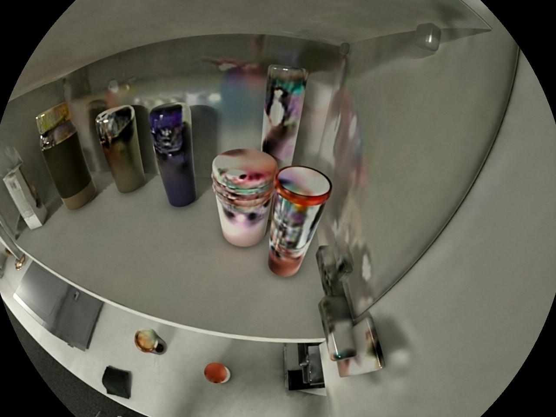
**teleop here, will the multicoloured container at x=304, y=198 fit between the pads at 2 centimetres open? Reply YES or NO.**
NO

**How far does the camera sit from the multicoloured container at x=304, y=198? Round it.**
About 13 centimetres

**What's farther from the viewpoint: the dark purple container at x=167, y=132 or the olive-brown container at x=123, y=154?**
The olive-brown container

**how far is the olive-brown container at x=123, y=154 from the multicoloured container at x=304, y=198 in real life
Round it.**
About 29 centimetres

